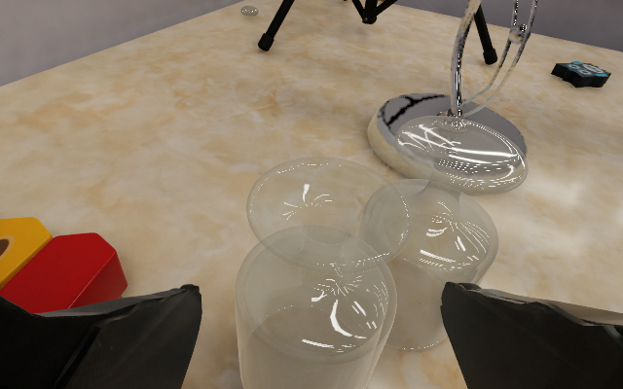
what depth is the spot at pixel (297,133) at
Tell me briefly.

Roughly 37.4 cm from the viewpoint.

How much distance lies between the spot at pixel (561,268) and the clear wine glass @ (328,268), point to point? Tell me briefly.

Roughly 23.7 cm.

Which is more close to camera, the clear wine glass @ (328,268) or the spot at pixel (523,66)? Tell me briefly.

the clear wine glass @ (328,268)

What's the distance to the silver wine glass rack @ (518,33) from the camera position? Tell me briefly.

27.0 cm.

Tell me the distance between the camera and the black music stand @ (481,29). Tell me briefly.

It's roughly 54.2 cm from the lens.

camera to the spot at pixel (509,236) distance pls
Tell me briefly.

Roughly 28.8 cm from the viewpoint.

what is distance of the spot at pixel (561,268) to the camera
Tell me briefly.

Somewhere near 26.8 cm.

